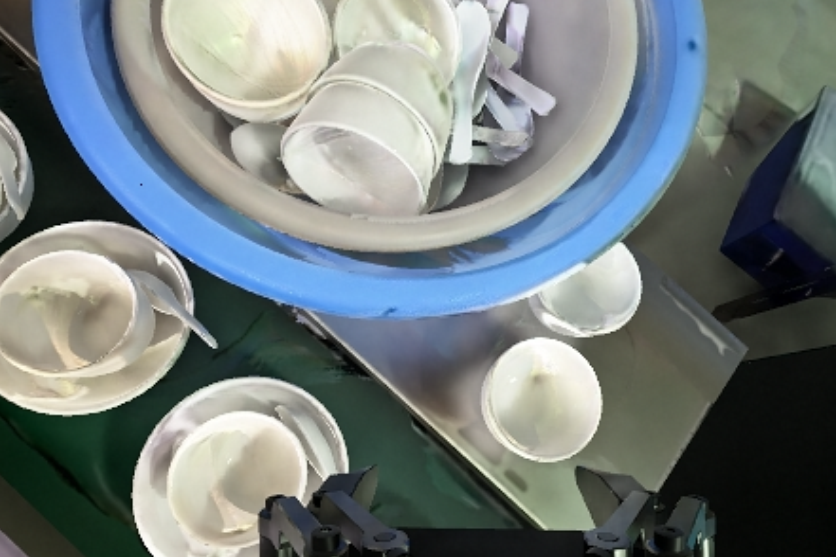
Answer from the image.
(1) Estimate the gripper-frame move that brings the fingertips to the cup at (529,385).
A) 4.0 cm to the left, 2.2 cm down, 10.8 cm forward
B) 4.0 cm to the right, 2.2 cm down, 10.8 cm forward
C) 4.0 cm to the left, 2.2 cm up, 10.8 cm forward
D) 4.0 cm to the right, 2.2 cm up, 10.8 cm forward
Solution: D
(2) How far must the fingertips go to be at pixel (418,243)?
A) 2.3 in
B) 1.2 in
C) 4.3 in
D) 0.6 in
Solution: C
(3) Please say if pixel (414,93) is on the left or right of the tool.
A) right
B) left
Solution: B
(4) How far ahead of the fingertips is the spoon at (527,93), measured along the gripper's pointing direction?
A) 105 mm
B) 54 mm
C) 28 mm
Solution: A
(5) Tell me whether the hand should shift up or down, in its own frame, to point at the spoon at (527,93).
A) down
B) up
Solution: B
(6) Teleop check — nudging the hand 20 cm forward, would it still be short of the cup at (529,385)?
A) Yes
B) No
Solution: B
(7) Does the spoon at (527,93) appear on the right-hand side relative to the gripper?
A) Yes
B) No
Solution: A
